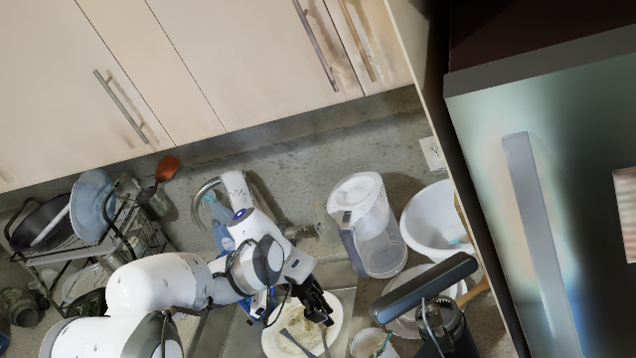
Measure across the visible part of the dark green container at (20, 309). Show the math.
Real size ≈ 14.1 cm
Edge pixels: (15, 326), (27, 291)
Size in pixels = √((27 - 15)² + (326 - 291)²) = 37 px
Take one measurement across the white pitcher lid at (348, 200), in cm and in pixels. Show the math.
Real size ≈ 17.6 cm
Edge pixels: (330, 217), (378, 174)
Size in pixels = √((378 - 330)² + (217 - 174)²) = 64 px
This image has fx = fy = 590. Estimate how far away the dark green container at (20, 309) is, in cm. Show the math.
Depth = focal length × real size / size in pixels = 590 × 14.1 / 37 = 224.8 cm
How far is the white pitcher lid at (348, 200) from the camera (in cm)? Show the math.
Depth = focal length × real size / size in pixels = 590 × 17.6 / 64 = 162.2 cm
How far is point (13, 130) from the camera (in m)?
1.469
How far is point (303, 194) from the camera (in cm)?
180.7
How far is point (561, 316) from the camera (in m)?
0.730
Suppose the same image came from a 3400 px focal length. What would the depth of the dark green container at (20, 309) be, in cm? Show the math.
Depth = focal length × real size / size in pixels = 3400 × 14.1 / 37 = 1295.7 cm
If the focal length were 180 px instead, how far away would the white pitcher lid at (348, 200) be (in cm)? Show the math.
Depth = focal length × real size / size in pixels = 180 × 17.6 / 64 = 49.5 cm
